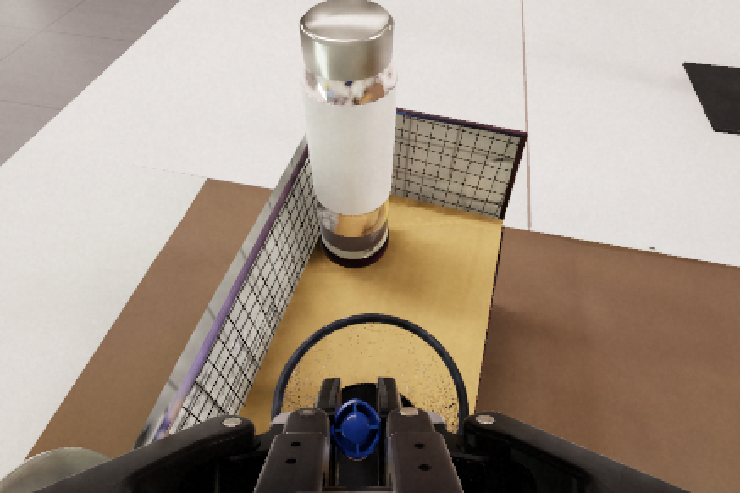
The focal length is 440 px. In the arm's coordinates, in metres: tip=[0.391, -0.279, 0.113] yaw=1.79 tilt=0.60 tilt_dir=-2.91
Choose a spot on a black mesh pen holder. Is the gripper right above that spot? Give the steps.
Black mesh pen holder: pixel (410, 326)
Going straight down, the gripper lands at: (359, 439)
Gap right in the picture ≈ 0.026 m
Gap up in the picture ≈ 0.048 m
Picture right, in the arm's axes = (cos(yaw), sin(yaw)) = (cos(1.79), sin(1.79)) = (-0.217, 0.976)
Picture up, in the arm's axes = (-sin(yaw), cos(yaw)) = (-0.976, -0.217)
Move = gap right · picture right + gap up · picture up = 0.026 · (-0.217, 0.976) + 0.048 · (-0.976, -0.217) = (-0.052, 0.015) m
Target = tip + move = (0.391, -0.279) + (-0.052, 0.015) = (0.339, -0.264) m
Length of the move = √((-0.052)² + 0.015²) = 0.054 m
Lined up (within 0.02 m)? 0.054 ≥ 0.02, so no
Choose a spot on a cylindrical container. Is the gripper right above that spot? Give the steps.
Cylindrical container: pixel (359, 138)
Going straight down, the gripper lands at: (359, 439)
Gap right in the picture ≈ 0.002 m
Gap up in the picture ≈ 0.147 m
Picture right, in the arm's axes = (cos(yaw), sin(yaw)) = (cos(1.79), sin(1.79)) = (-0.217, 0.976)
Picture up, in the arm's axes = (-sin(yaw), cos(yaw)) = (-0.976, -0.217)
Move = gap right · picture right + gap up · picture up = 0.002 · (-0.217, 0.976) + 0.147 · (-0.976, -0.217) = (-0.144, -0.030) m
Target = tip + move = (0.391, -0.279) + (-0.144, -0.030) = (0.247, -0.309) m
Length of the move = √((-0.144)² + (-0.030)²) = 0.147 m
Lined up (within 0.02 m)? 0.147 ≥ 0.02, so no
